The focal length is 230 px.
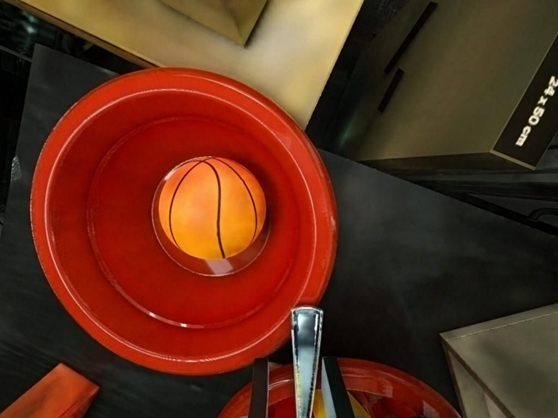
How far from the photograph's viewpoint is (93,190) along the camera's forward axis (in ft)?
0.464

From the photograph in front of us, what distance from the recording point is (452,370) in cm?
17.4

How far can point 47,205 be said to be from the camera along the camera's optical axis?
0.410 ft

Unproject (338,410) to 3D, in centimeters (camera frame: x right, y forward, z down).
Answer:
(2.3, 8.9, 8.0)

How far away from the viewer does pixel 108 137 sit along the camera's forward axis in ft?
0.427

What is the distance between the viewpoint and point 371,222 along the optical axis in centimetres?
16.8

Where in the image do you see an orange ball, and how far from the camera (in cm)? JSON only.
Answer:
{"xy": [216, 222], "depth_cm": 11.1}

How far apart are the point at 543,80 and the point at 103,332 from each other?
16.05 inches

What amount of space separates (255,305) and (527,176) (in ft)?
0.961

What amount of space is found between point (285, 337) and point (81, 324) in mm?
121

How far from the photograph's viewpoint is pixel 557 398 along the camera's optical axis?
116 millimetres

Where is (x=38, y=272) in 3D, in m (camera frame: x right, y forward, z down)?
(-0.203, 0.191, 0.054)

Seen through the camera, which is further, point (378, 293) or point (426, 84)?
point (426, 84)

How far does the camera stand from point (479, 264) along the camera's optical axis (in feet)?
0.548

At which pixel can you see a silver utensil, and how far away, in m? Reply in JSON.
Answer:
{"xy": [307, 319], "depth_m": 0.120}

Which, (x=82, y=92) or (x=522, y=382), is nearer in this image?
(x=522, y=382)

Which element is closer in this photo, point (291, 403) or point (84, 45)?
point (291, 403)

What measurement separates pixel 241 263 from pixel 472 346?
0.569ft

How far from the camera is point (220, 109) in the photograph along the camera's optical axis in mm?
119
